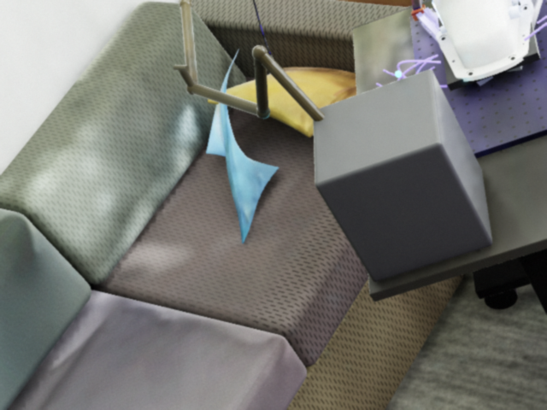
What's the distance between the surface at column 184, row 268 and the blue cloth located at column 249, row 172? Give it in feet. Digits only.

0.8

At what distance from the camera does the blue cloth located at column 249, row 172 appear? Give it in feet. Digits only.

10.8

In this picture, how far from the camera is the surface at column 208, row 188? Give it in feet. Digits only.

11.2

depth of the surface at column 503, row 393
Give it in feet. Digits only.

10.7

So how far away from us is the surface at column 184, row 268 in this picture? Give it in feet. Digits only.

10.7

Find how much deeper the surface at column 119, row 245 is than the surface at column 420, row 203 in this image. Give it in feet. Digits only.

3.0

